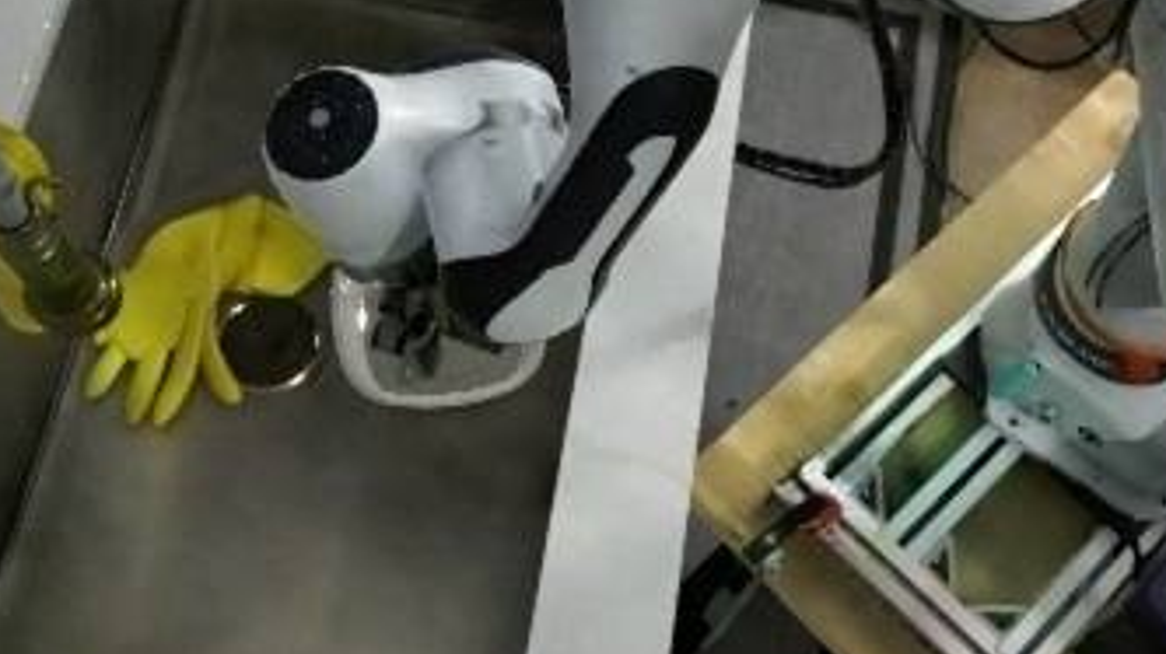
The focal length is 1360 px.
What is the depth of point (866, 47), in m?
2.166
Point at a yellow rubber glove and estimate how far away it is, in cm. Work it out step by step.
Location: (190, 285)
Endpoints: (126, 420), (264, 199)
Size in the image = sqrt((264 - 126)^2 + (420 - 199)^2) = 261 px
True size: about 21.7 cm
Depth = focal length * true size / size in the image = 1360 * 21.7 / 261 = 113.1 cm
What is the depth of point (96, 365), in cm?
108.7
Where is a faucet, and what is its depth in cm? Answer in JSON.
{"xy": [71, 278], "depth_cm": 72.2}
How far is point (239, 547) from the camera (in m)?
1.055
